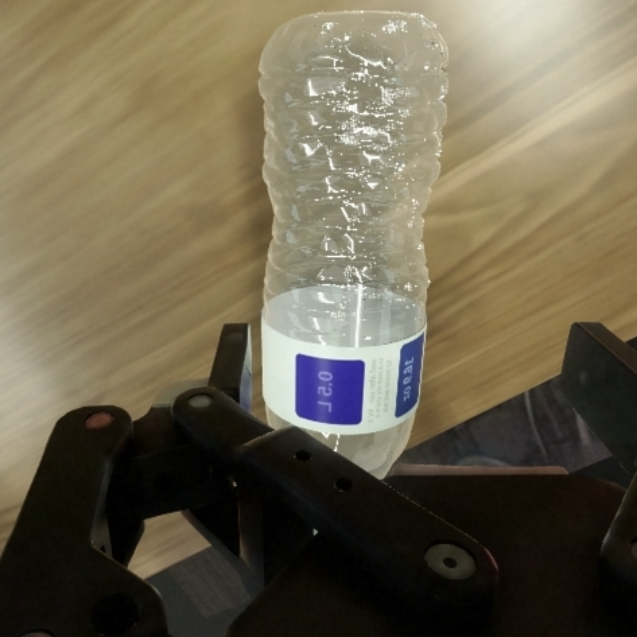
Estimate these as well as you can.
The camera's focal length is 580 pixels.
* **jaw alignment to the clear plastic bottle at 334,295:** left by 1.7 centimetres; up by 0.3 centimetres
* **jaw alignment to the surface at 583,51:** right by 8.0 centimetres; up by 7.7 centimetres
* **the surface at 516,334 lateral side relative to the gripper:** right
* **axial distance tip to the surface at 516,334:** 8.6 centimetres
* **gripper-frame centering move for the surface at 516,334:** right by 7.3 centimetres; down by 4.0 centimetres
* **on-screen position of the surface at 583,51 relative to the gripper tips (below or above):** above
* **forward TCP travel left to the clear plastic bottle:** 2.3 centimetres
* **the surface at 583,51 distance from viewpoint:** 22.0 centimetres
